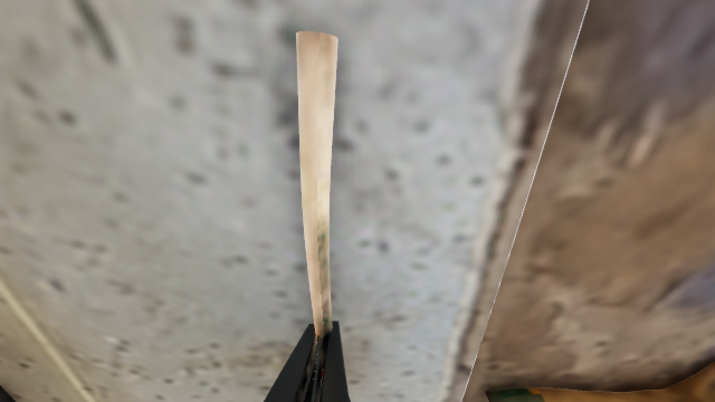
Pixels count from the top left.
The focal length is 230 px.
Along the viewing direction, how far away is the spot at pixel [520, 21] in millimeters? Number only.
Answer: 70
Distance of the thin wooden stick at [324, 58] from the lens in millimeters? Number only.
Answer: 49
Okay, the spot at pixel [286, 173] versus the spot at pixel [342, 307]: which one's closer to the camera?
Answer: spot at pixel [286, 173]
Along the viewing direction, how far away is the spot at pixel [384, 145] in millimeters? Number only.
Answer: 85
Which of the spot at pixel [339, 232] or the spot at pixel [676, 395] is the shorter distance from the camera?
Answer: spot at pixel [339, 232]
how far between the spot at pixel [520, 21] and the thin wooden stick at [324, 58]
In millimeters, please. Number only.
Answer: 64
